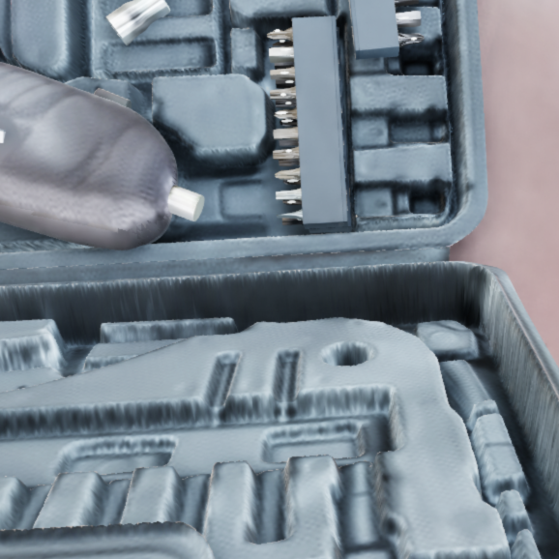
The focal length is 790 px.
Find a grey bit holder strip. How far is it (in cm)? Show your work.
Pixel: (312, 73)
Opposite edges: (300, 17), (313, 228)
Apparent span = sqrt((313 - 300)^2 + (228 - 17)^2) = 211 px
Physical span: about 8.3 cm
Depth = focal length * physical span / apparent span = 790 * 8.3 / 211 = 31.1 cm
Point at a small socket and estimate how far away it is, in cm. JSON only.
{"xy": [125, 16], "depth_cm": 31.1}
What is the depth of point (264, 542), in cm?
17.3
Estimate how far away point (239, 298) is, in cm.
28.7
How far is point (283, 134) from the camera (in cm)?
30.5
